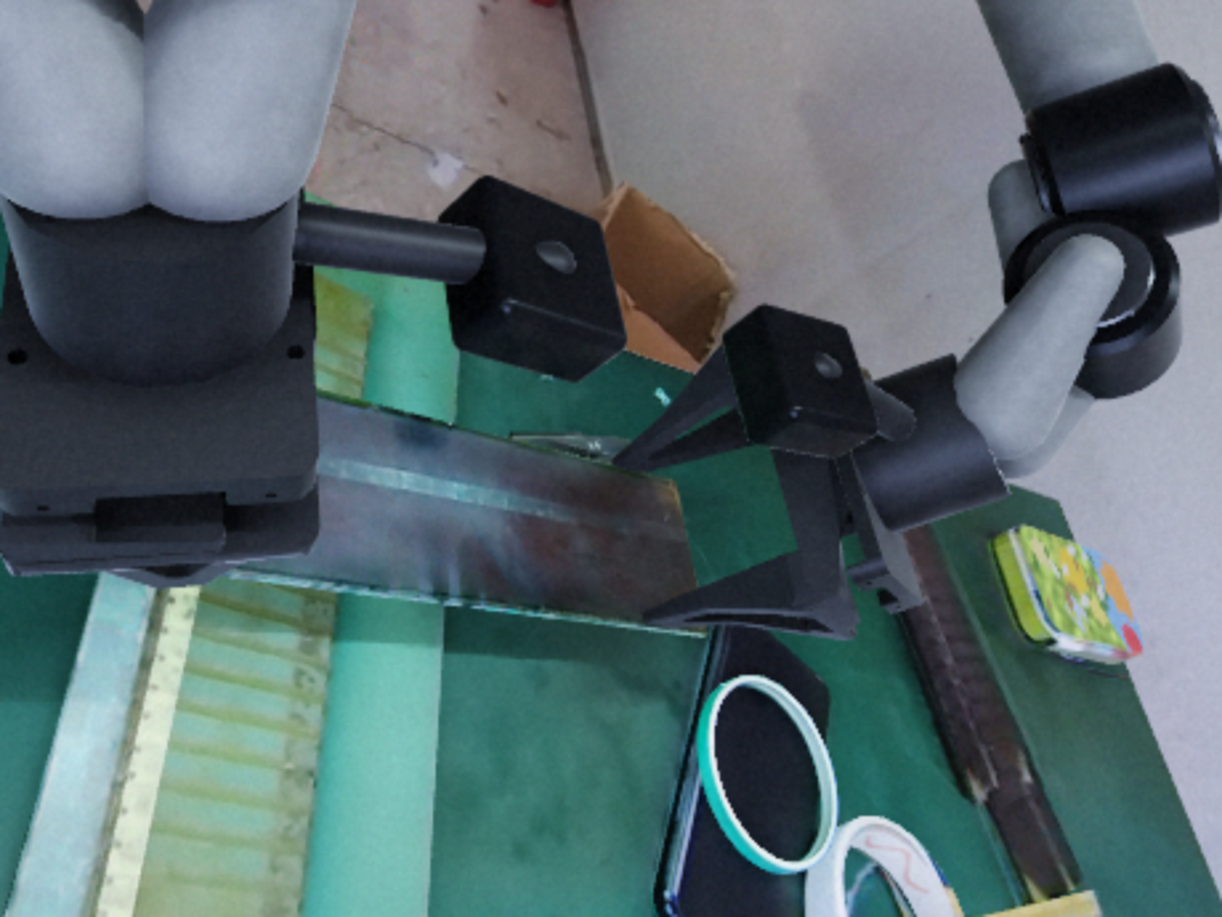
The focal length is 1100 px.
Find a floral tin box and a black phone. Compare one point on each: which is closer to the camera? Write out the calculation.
Floral tin box: pixel (1085, 615), depth ≈ 75.5 cm
Black phone: pixel (753, 907), depth ≈ 44.6 cm
Compare the depths: 44.6 < 75.5
Closer: black phone
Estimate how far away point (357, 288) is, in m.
0.487
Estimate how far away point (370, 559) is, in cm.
35.7
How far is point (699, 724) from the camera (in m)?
0.477
